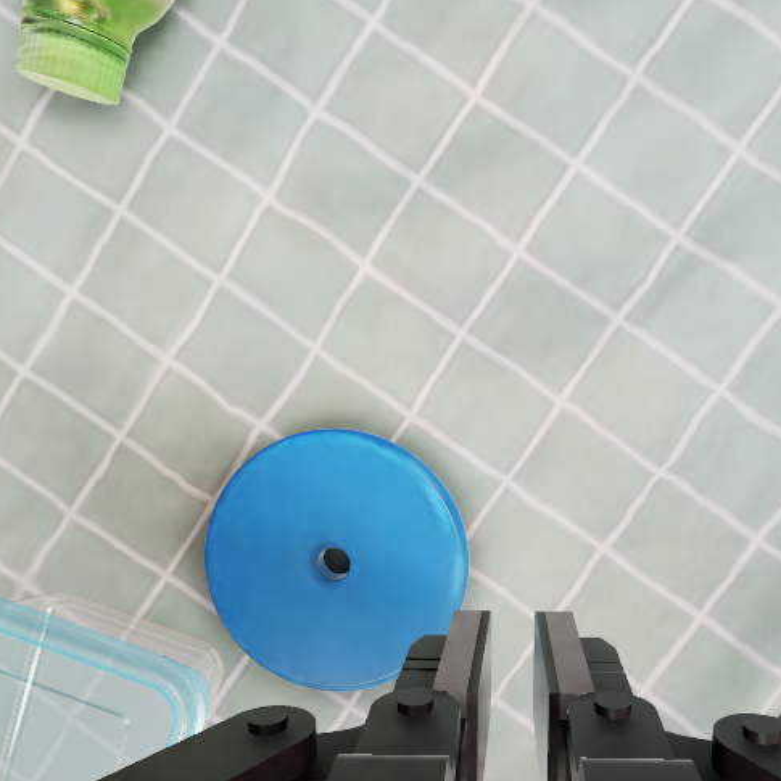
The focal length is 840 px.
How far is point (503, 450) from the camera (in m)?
0.34
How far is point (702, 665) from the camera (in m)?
0.34
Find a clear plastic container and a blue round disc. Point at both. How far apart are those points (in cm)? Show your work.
Clear plastic container: at (100, 617), depth ≈ 34.2 cm
Blue round disc: at (308, 643), depth ≈ 34.2 cm
Gap across the image ≈ 8.5 cm
Depth gap = 34.2 - 34.2 = 0.0 cm
Distance = sqrt(gap across the image^2 + depth gap^2) = sqrt(8.5^2 + 0.0^2) = 8.5 cm
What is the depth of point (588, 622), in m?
0.34
